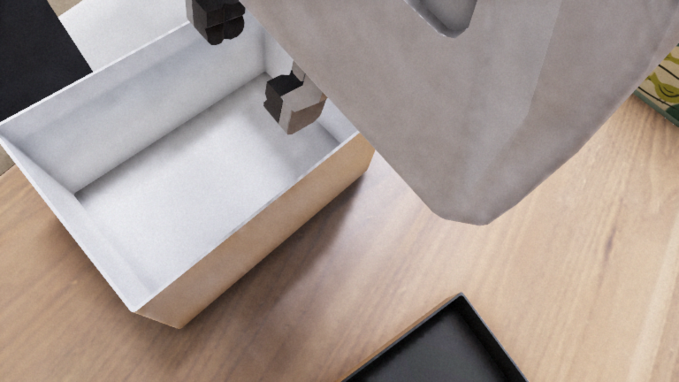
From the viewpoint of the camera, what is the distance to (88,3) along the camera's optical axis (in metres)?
0.946

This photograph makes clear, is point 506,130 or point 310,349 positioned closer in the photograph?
point 506,130

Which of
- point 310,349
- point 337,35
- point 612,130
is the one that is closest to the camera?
point 337,35

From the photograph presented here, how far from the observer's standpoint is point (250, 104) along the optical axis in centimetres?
29.3

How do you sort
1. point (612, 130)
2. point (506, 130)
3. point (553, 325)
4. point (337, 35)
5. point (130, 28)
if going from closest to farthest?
point (506, 130), point (337, 35), point (553, 325), point (612, 130), point (130, 28)

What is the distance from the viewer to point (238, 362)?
0.228 m

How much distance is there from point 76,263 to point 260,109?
0.150m

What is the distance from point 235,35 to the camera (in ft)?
0.559

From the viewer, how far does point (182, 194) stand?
260mm

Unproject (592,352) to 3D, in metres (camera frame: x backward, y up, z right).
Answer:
(-0.254, -0.101, 0.159)

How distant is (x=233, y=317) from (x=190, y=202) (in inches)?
3.06

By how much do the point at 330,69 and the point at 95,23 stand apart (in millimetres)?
1058

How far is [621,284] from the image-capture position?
27.5 centimetres

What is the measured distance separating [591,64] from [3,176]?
1.032 ft

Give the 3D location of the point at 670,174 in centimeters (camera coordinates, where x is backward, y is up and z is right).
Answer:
(-31.7, 1.3, 25.9)

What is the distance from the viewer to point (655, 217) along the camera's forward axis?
300 mm

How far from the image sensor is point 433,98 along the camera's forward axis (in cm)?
7.8

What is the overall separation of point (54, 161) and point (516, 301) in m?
0.286

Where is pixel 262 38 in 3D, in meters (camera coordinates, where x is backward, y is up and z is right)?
(-0.275, 0.103, -0.052)

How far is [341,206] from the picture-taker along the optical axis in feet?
0.895

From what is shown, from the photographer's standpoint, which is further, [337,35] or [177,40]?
[177,40]

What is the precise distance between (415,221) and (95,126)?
201mm

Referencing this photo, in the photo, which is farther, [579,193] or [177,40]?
[579,193]
